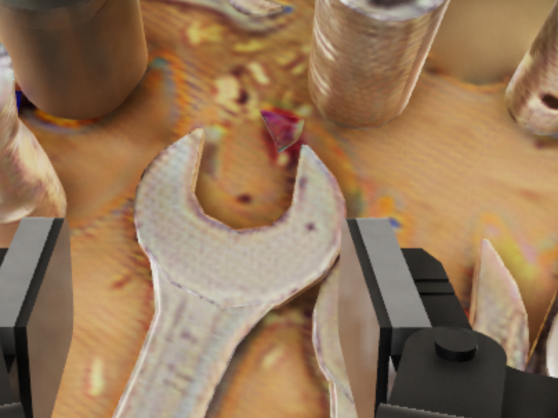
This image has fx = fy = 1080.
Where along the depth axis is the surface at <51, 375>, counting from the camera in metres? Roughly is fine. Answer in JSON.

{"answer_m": 0.15}

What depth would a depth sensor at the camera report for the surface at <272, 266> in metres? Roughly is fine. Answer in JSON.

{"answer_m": 0.27}

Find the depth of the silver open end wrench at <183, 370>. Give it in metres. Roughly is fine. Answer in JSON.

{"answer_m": 0.26}

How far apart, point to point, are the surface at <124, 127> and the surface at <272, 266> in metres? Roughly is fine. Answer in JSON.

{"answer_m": 0.06}

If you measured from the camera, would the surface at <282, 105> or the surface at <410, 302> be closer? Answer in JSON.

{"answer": "surface at <410, 302>"}

